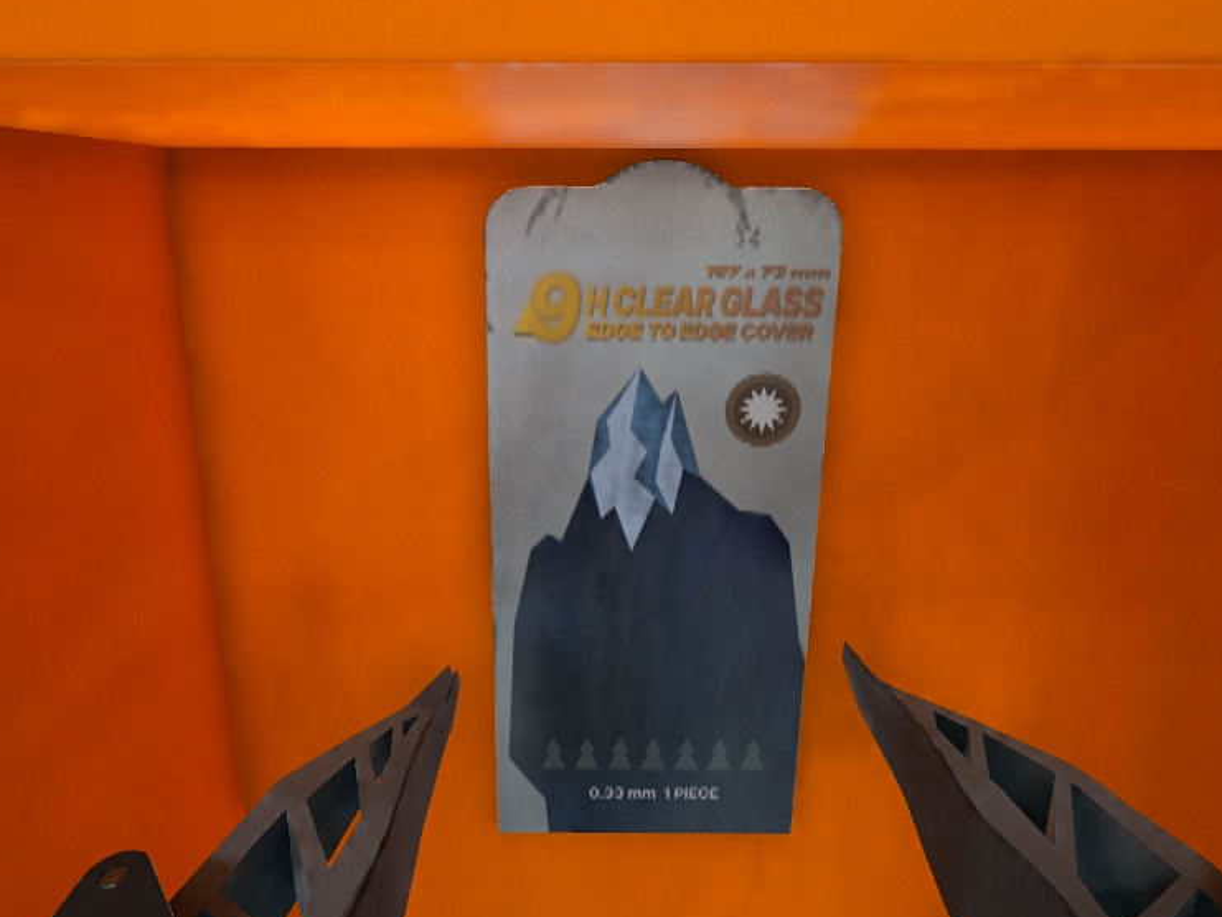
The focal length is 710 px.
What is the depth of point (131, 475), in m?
0.14
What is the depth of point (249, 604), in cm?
16.9
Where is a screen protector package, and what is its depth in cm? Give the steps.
Pixel: (662, 611)
Edges: (490, 494), (819, 497)
Size in pixels = sqrt((819 - 490)^2 + (497 - 494)^2) = 329 px
Actual size: about 7.4 cm
Depth = focal length * actual size / size in pixels = 710 * 7.4 / 329 = 16.0 cm
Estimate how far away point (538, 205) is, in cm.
14.5
